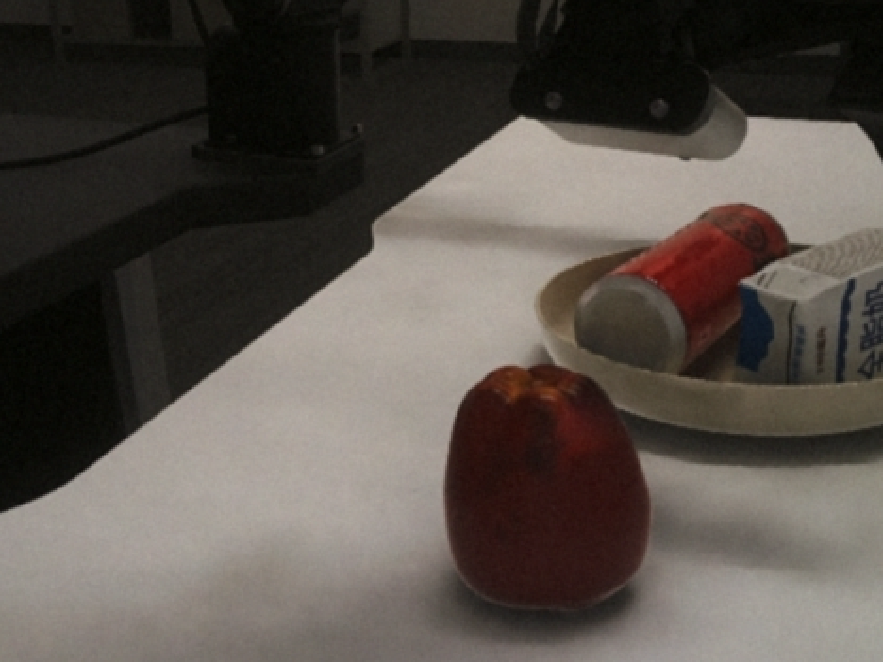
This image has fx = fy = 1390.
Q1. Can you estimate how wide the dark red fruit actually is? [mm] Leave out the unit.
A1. 71

